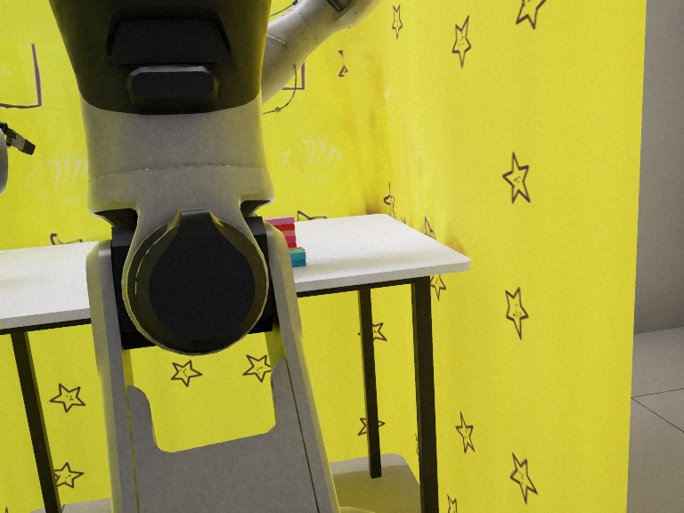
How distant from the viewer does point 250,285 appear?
61.9 centimetres

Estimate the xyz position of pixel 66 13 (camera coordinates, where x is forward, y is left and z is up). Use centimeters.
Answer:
(69.1, 30.7, 27.0)

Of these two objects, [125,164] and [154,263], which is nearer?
[154,263]

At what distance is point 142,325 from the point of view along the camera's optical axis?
647mm

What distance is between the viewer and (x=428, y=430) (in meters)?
1.20

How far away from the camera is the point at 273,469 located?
0.67 m

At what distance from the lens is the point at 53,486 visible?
5.114 ft

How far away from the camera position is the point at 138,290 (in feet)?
1.96

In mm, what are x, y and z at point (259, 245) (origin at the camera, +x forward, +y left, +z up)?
(752, 100, 14)

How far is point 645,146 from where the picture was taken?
2474mm

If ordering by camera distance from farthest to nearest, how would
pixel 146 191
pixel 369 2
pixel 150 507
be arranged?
pixel 369 2 > pixel 146 191 > pixel 150 507

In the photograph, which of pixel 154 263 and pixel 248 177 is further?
pixel 248 177

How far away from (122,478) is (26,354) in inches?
38.88

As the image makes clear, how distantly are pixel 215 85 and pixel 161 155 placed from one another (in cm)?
10.1

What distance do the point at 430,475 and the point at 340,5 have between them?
0.90 m

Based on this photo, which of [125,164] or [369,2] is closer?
[125,164]

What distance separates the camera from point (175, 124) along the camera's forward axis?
0.70m

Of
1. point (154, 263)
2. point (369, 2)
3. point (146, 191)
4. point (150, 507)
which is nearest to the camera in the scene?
point (154, 263)

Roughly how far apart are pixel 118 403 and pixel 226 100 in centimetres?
36.4

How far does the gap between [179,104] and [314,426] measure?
1.294 feet

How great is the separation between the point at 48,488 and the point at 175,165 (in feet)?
4.03

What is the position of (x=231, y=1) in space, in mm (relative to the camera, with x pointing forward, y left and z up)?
(694, 124, 286)

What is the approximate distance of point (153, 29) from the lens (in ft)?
2.24
